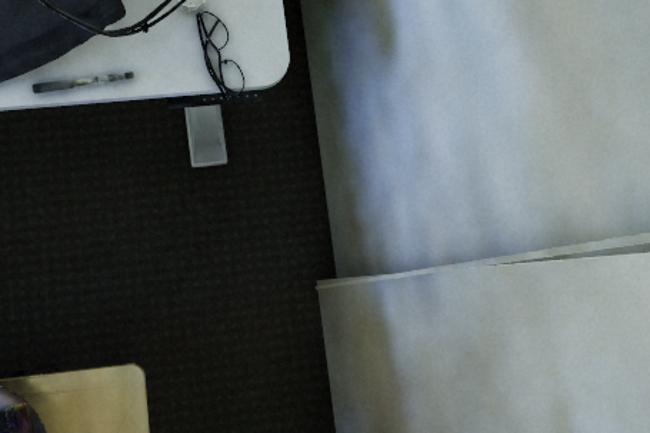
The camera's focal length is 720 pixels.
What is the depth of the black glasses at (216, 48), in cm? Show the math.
Physical size ≈ 13.8 cm
Edges: (203, 11), (234, 97)
Size in pixels = √((234 - 203)² + (97 - 11)²) = 91 px
Depth = focal length × physical size / size in pixels = 720 × 13.8 / 91 = 109.2 cm
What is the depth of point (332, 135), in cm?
168.6
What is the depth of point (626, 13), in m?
0.587
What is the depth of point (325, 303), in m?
1.702
